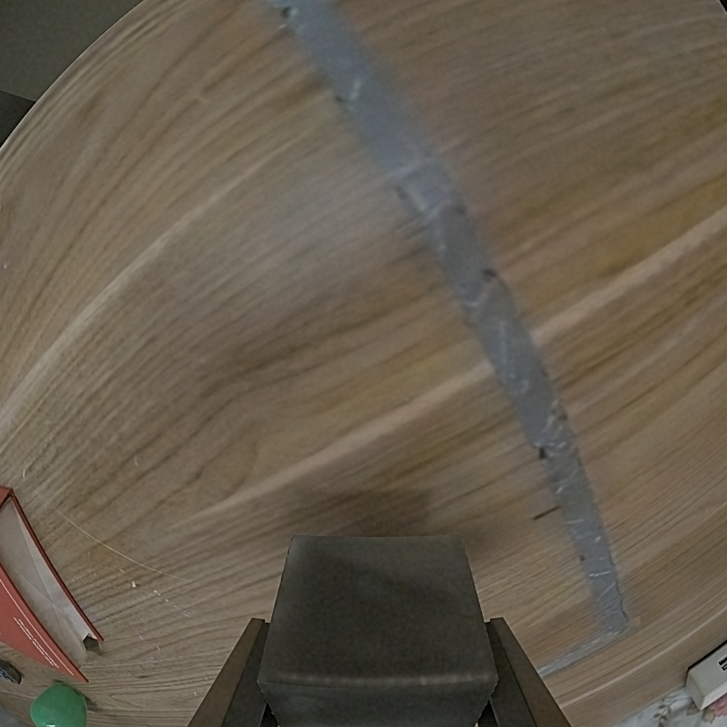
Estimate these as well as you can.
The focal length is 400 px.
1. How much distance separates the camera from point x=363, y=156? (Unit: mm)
128 mm
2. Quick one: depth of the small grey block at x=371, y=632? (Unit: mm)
83 mm
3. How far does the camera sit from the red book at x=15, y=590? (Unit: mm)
158 mm
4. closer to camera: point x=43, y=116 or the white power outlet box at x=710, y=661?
point x=43, y=116
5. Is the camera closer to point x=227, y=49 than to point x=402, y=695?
no
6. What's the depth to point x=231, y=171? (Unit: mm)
130 mm
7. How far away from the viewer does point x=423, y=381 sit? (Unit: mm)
151 mm
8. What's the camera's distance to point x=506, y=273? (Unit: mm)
138 mm
